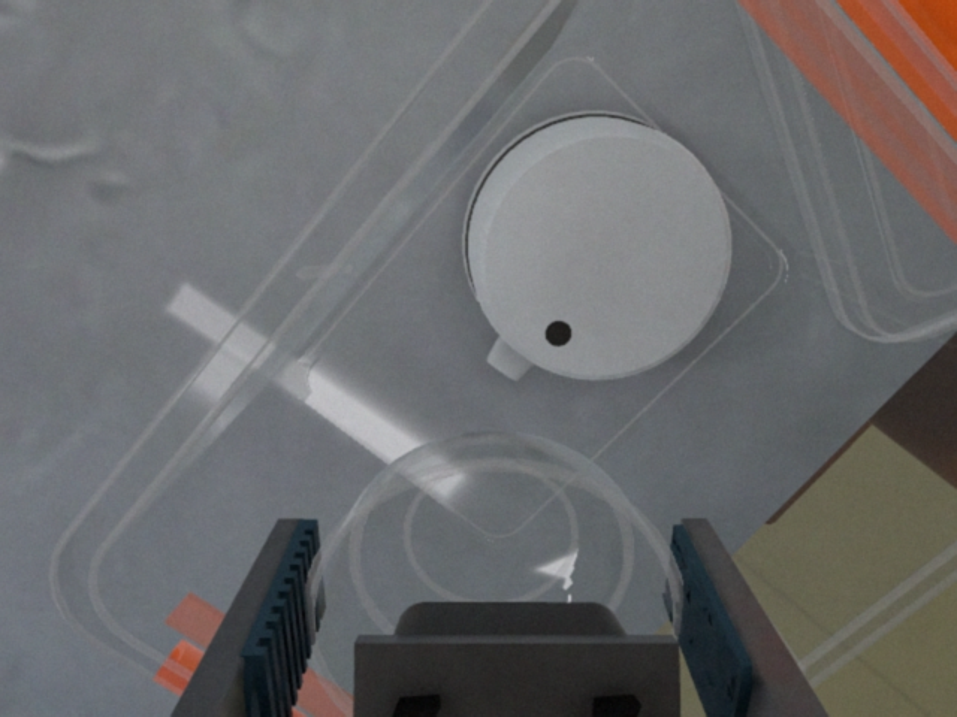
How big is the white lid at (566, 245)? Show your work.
Physical span ≈ 8.8 cm
Edge pixels: (462, 247), (731, 242)
Span in pixels = sqrt((731 - 462)^2 + (247 - 242)^2) = 269 px
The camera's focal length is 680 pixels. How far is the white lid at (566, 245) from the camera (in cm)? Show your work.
Depth = focal length * physical span / span in pixels = 680 * 8.8 / 269 = 22.2 cm
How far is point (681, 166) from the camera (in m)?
0.209
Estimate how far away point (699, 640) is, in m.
0.131
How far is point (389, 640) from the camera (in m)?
0.057
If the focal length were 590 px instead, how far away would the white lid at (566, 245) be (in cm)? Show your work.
Depth = focal length * physical span / span in pixels = 590 * 8.8 / 269 = 19.3 cm
